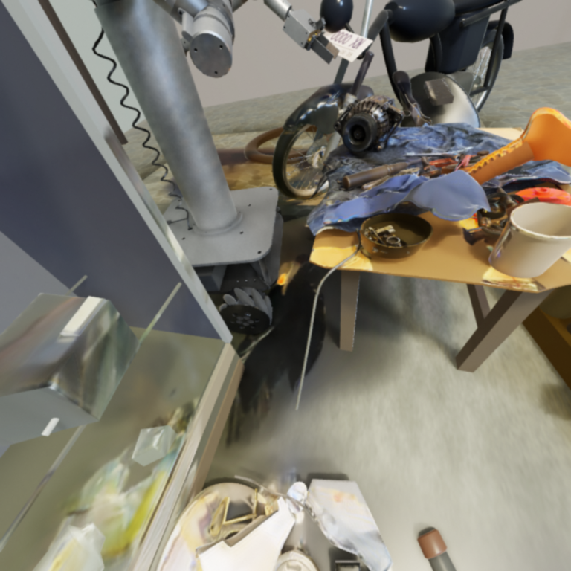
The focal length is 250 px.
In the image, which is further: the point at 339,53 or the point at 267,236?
the point at 339,53

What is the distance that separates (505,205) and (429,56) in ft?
5.913

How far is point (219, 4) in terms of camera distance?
342mm

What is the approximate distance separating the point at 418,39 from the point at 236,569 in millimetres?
2164

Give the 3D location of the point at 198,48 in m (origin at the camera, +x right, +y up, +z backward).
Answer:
(-0.122, 0.330, -0.344)

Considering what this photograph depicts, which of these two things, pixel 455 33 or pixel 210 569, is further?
pixel 455 33

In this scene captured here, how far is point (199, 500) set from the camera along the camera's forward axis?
0.542m

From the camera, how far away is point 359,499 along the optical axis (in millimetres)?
513

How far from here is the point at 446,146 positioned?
2.341ft

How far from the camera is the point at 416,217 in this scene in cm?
44.7

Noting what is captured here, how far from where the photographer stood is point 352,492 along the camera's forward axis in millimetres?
523

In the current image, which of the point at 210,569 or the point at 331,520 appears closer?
the point at 210,569

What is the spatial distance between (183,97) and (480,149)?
0.784 meters

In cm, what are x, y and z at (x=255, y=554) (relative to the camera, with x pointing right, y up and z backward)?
(-5.5, -49.1, -45.2)

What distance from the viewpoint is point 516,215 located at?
1.252ft

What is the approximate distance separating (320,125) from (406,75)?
1.486 ft

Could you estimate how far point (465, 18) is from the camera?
134.0 centimetres
